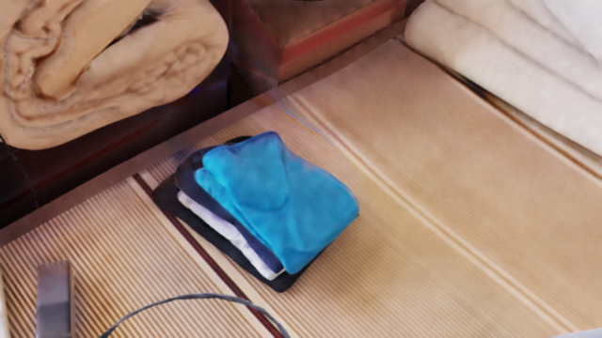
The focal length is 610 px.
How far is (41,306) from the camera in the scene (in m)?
0.941

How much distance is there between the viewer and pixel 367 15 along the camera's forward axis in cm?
148.6

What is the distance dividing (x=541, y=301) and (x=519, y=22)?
642 millimetres

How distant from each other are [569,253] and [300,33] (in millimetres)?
722

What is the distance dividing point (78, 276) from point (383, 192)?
58.8 cm

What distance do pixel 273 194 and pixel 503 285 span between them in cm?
44.8

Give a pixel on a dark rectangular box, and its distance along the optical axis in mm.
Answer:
(52, 276), 976 mm

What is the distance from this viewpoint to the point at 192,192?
105.5 centimetres

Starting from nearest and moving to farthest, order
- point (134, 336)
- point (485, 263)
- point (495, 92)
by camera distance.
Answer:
point (134, 336) → point (485, 263) → point (495, 92)

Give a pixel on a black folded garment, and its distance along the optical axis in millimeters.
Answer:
(165,198), 1126 millimeters

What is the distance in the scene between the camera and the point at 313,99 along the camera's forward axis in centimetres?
136.8

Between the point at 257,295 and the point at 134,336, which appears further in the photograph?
the point at 257,295

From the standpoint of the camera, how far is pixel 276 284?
1.037 meters

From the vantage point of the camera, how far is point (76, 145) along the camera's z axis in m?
1.233

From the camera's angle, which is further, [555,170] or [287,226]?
[555,170]

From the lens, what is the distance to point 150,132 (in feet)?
4.527

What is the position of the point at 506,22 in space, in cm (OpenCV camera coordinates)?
(46.6, -33.3, 137.5)

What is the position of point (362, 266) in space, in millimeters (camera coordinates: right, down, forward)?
(111, 176, 1095)

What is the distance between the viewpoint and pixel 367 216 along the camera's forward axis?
116.8 cm
